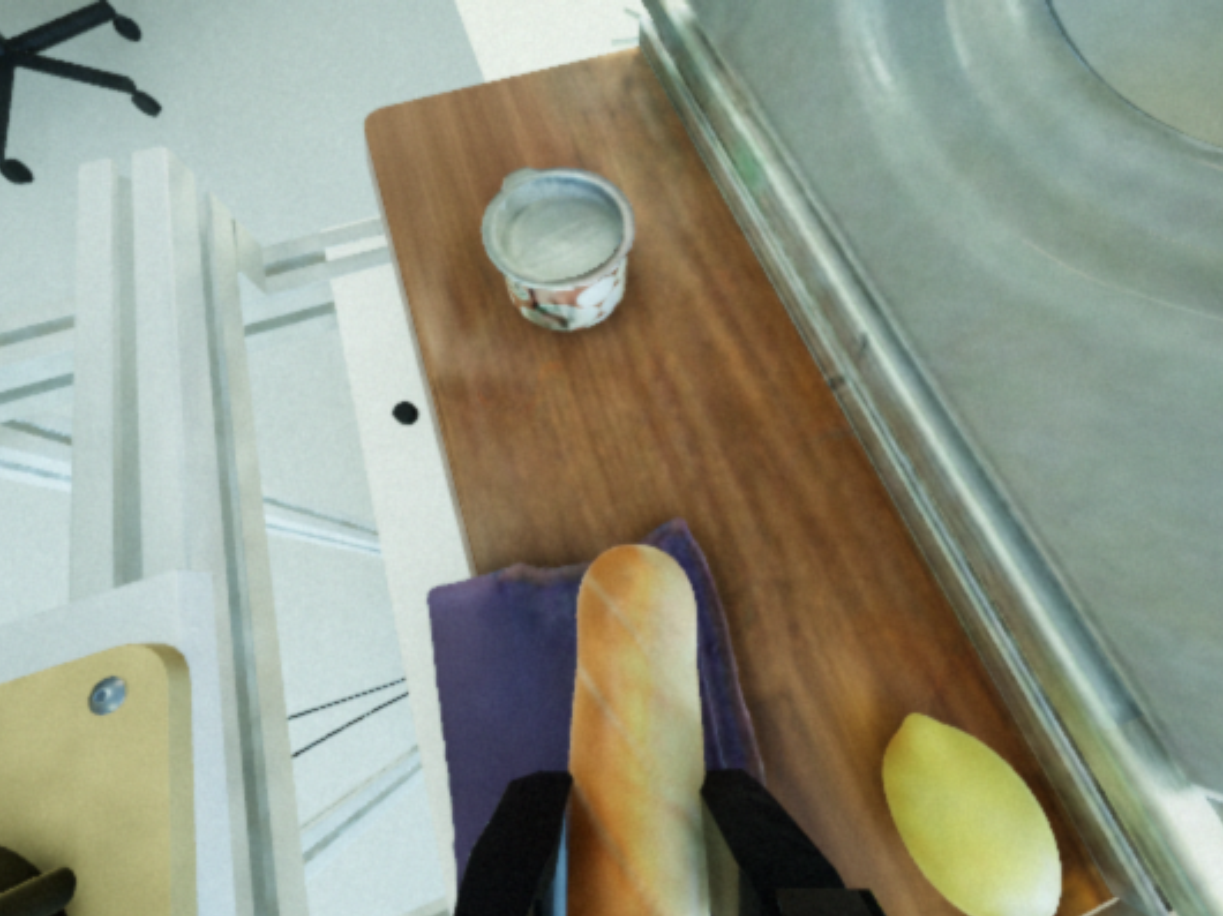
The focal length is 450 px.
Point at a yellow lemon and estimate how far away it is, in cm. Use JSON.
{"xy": [954, 843], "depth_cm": 12.4}
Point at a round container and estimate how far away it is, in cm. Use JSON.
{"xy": [564, 208], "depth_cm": 20.8}
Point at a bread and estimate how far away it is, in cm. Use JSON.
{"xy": [649, 824], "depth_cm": 9.2}
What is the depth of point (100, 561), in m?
0.144
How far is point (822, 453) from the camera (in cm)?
19.7
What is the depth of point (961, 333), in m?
0.144
